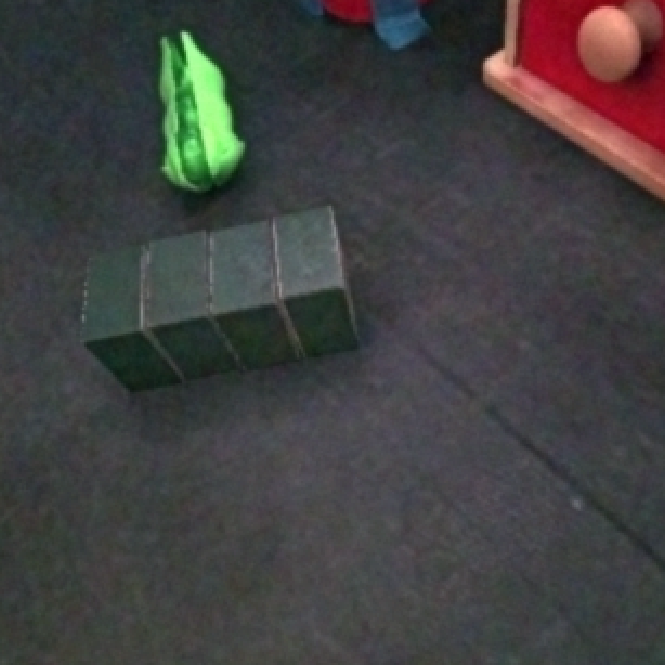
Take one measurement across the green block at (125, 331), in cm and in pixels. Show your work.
Real size ≈ 5.0 cm
Opposite edges: (103, 253), (141, 389)
Size in the image = √((141 − 103)² + (389 − 253)²) = 141 px
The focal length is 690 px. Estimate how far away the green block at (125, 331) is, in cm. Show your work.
Depth = focal length × real size / size in the image = 690 × 5.0 / 141 = 24.5 cm
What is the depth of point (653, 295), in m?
0.248
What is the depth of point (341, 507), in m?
0.226
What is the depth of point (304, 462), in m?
0.237
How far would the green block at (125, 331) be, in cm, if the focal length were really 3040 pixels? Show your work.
Depth = focal length × real size / size in the image = 3040 × 5.0 / 141 = 107.8 cm
